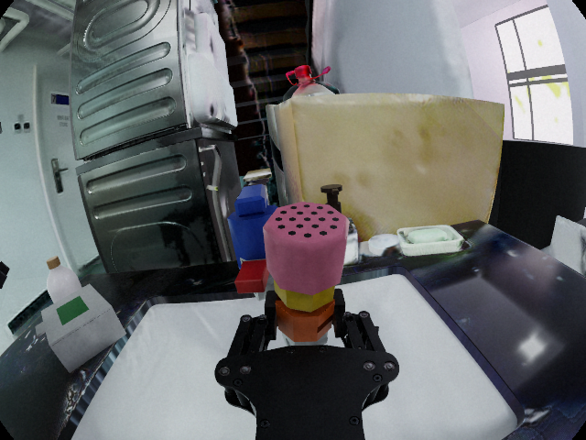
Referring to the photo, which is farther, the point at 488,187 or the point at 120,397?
the point at 488,187

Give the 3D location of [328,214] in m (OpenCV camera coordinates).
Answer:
(0.019, -0.003, 0.128)

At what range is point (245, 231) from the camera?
200mm

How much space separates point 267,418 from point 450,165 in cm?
52.2

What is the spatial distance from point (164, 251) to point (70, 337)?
0.530 m

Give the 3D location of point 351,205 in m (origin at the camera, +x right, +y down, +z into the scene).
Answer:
(0.112, -0.027, 0.460)

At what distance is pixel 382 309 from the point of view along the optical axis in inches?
14.95

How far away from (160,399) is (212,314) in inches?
6.65

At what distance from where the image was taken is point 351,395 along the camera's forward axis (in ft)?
0.281

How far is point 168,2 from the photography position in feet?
1.537

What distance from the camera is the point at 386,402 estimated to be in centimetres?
25.2

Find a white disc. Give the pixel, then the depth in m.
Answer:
(391, 248), 0.394 m

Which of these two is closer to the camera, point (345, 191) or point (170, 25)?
point (345, 191)

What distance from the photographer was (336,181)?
437mm

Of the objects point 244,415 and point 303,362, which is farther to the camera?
point 244,415

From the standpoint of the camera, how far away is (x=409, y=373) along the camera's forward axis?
0.869 ft

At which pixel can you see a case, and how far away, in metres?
(85, 318), 0.219 metres

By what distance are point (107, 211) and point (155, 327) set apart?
540mm

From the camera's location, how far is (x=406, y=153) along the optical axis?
16.33 inches
